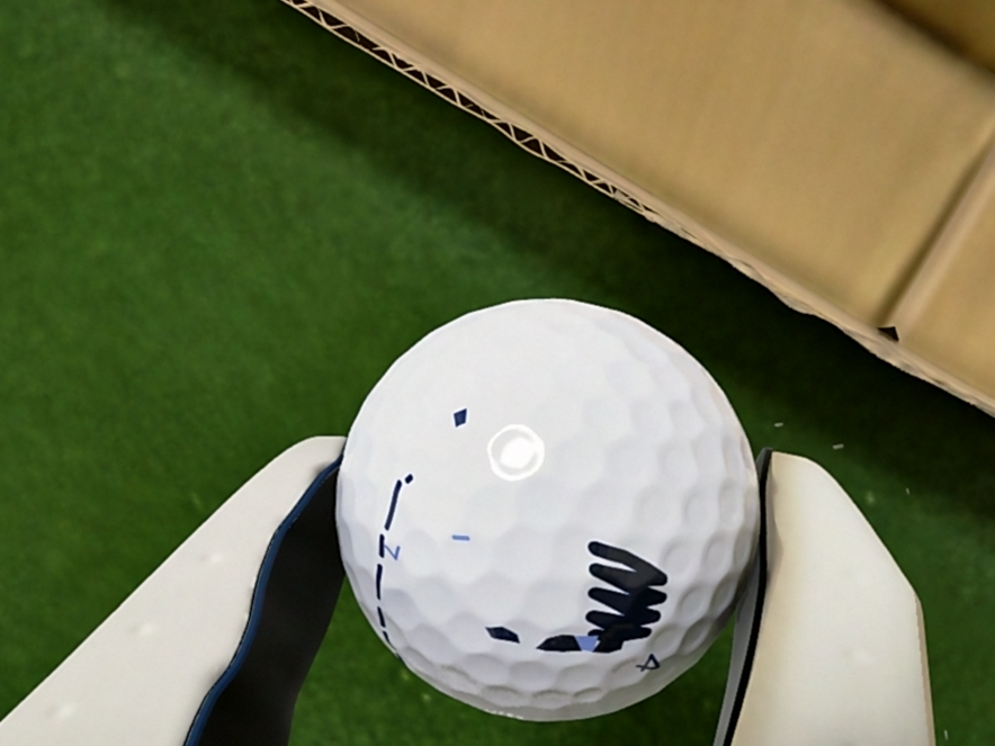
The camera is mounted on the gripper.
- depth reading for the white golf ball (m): 0.08
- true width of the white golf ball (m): 0.04
